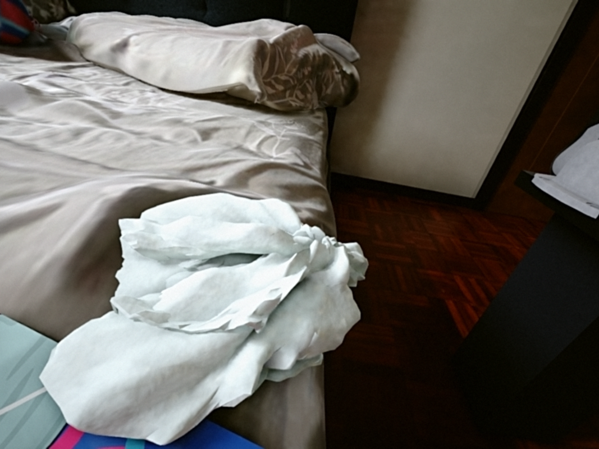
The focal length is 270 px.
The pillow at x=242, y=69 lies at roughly 456 millimetres from the camera.
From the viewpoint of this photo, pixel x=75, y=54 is 674 millimetres away.
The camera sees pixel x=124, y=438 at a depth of 72 millimetres.
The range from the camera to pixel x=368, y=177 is 1345 millimetres.
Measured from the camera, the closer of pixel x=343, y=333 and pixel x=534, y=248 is pixel x=343, y=333.
